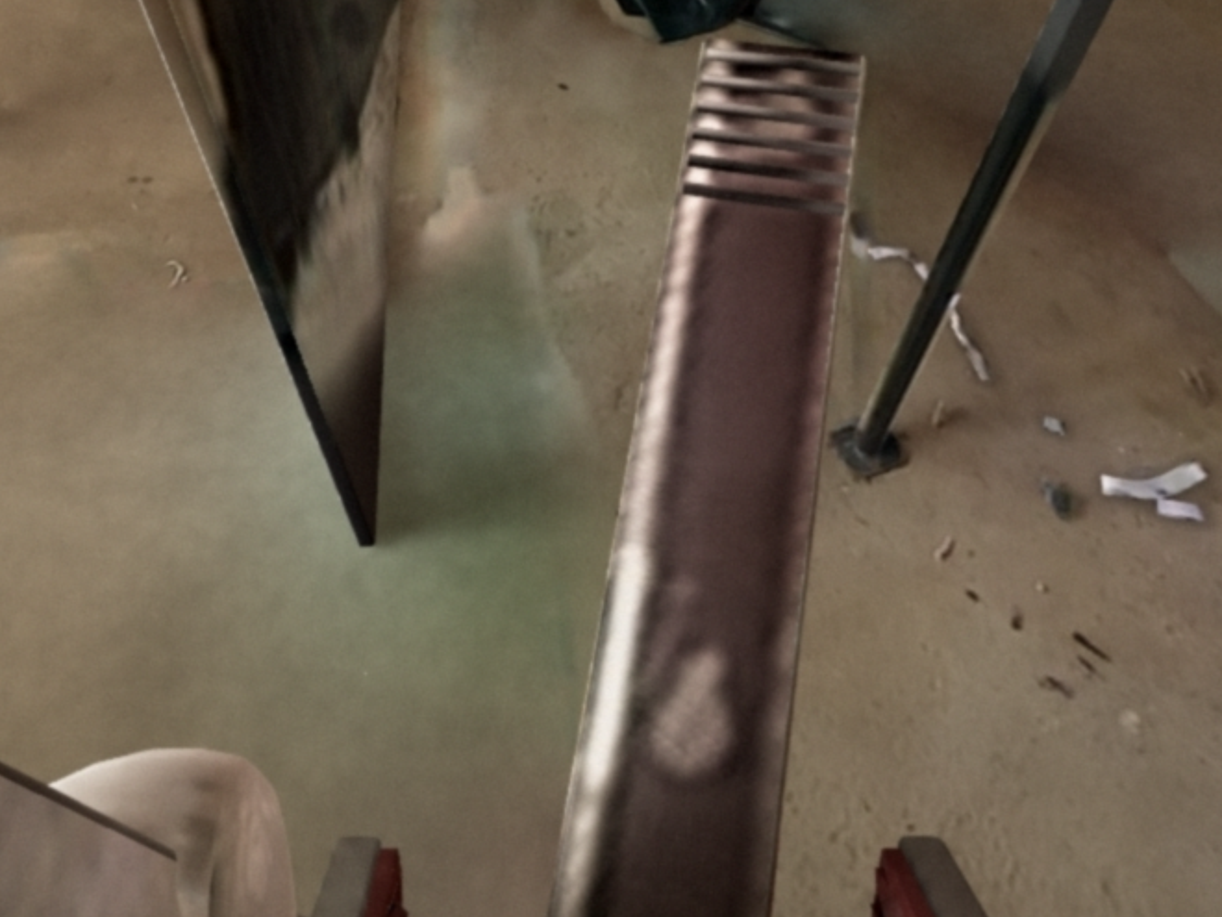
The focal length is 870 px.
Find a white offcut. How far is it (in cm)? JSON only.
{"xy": [1193, 473], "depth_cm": 107.2}
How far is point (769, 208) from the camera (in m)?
0.122
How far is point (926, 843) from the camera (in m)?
0.103
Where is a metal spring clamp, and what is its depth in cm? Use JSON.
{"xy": [632, 829], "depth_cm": 10.0}
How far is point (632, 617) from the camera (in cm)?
10.7
